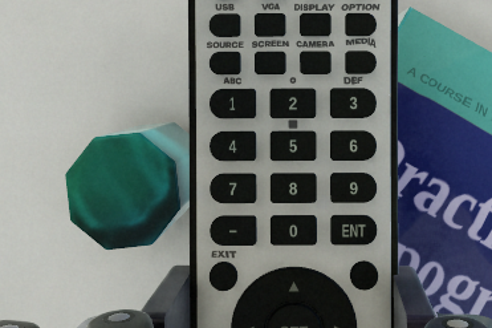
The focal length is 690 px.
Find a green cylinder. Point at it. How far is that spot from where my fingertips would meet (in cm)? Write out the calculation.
Where the fingertips would meet: at (294, 304), depth ≈ 17.6 cm
Green cylinder: at (120, 197), depth ≈ 22.8 cm
Ahead = object depth − fingertip depth = 22.8 − 17.6 = 5.2 cm
Right of the fingertips ≈ -6.0 cm
Down from the fingertips ≈ -2.0 cm
Total distance = √(ahead² + right² + down²) = √(5.2² + (-6.0)² + (-2.0)²) = 8.2 cm
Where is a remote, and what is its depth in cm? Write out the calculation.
Position in the image: (281, 267)
Edges: (189, 130), (397, 130)
Size in pixels = 397 − 189 = 208 px
Actual size ≈ 4.8 cm
Distance from the camera = focal length × actual size ÷ size in pixels = 690 × 4.8 ÷ 208 = 15.9 cm
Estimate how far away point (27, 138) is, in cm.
28.2
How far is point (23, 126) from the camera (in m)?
0.28
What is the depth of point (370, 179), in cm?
15.9
